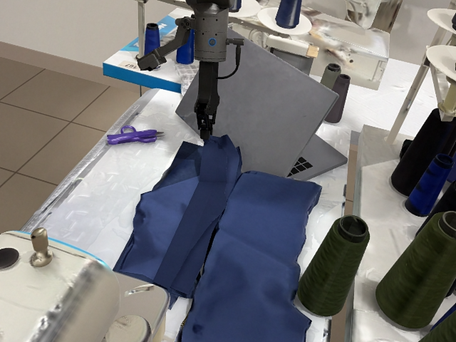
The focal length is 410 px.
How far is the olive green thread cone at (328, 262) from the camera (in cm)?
51.7
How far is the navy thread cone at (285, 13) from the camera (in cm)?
93.2
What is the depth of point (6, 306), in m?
0.32
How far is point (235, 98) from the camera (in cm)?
83.4
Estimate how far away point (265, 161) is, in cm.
77.1
